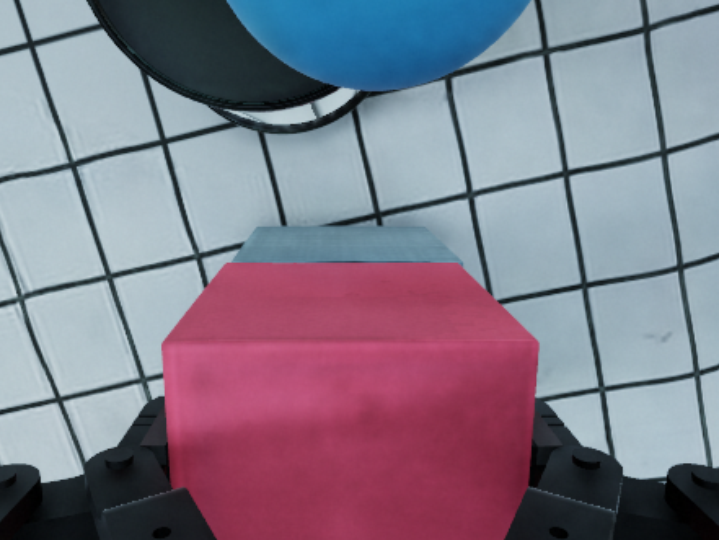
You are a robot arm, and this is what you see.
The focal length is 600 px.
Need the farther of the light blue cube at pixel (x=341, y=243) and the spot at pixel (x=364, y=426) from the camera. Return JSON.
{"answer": "light blue cube at pixel (x=341, y=243)"}
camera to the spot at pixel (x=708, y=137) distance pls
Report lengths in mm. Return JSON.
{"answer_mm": 245}
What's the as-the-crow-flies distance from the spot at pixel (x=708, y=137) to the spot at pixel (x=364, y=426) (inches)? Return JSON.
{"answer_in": 8.2}
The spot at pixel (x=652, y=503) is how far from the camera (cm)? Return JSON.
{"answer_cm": 10.6}
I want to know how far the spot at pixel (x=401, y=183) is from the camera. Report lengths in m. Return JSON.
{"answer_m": 0.243}
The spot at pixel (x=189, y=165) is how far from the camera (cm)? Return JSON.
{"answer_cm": 23.7}
